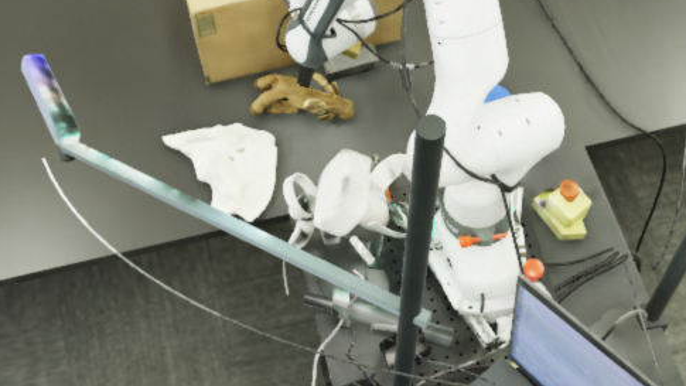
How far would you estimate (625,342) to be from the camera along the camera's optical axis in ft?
6.341

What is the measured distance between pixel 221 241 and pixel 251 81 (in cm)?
72.6

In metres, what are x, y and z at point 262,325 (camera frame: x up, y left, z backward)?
(-0.364, 0.221, -2.891)

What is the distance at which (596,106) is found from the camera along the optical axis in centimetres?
236.2

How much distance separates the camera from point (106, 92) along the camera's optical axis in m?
2.429

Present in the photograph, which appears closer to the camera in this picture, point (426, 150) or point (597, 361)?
point (426, 150)

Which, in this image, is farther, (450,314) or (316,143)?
(316,143)

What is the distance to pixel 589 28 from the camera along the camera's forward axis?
2469mm

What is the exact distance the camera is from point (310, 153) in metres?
2.328

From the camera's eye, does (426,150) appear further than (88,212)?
No

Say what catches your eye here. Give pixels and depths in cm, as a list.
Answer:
- white rounded gadget [364,215]: 183.4 cm
- stop button box [550,198]: 201.4 cm
- vr controller [297,208]: 190.4 cm
- brown toy [334,101]: 232.8 cm

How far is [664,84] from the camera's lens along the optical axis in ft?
7.825

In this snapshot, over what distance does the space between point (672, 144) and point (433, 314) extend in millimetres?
1469

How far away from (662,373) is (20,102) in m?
1.508

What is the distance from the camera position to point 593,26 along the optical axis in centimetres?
247.2

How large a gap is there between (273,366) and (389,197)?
36.56 inches

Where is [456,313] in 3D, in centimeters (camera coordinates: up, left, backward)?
(-22.2, -20.9, -195.8)

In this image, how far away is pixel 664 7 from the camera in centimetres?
249.1
